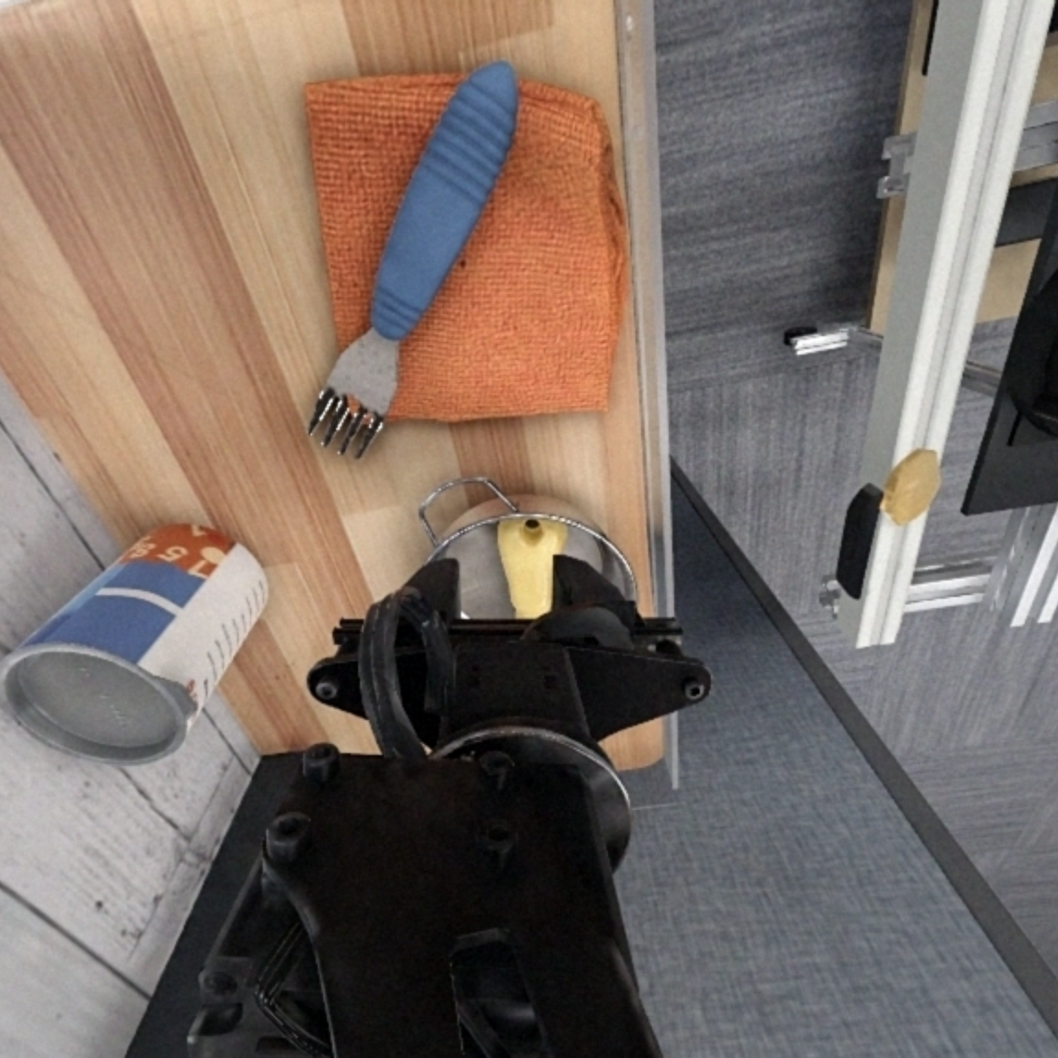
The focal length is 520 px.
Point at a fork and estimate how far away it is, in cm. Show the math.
Pixel: (454, 186)
Edges: (387, 241), (450, 269)
Span in pixels = √((450 − 387)² + (269 − 241)²) = 69 px
Real span ≈ 2.1 cm
Distance = focal length × real span / span in pixels = 520 × 2.1 / 69 = 15.8 cm
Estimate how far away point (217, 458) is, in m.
0.222
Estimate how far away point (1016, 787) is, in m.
1.321
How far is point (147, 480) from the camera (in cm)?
22.7
